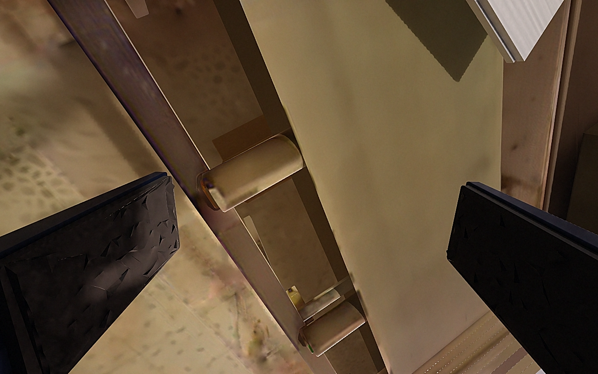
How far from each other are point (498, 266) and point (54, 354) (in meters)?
0.092

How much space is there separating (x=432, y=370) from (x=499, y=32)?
0.830 m

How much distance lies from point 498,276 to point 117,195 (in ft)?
0.303

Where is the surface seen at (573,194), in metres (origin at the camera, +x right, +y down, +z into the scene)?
(0.977, 0.026, 0.984)

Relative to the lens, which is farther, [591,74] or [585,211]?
[585,211]

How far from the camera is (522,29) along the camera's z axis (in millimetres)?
335

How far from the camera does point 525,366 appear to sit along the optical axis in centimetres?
70.5

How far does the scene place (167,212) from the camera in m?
0.084

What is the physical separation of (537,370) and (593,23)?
0.877 meters

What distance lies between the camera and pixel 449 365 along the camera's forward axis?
763 millimetres

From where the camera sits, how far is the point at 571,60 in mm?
707

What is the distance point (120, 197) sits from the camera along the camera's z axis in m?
0.066

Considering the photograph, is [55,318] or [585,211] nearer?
[55,318]

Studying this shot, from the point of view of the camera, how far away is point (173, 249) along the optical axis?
0.089 meters

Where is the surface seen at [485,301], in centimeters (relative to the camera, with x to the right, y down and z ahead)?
(4.7, 2.9, 7.0)

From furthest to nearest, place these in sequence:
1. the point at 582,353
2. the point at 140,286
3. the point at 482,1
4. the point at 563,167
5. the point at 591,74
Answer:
the point at 563,167, the point at 591,74, the point at 482,1, the point at 140,286, the point at 582,353

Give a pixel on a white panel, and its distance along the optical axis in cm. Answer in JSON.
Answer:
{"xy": [480, 15], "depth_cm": 31.8}

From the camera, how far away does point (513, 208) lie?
0.212 ft
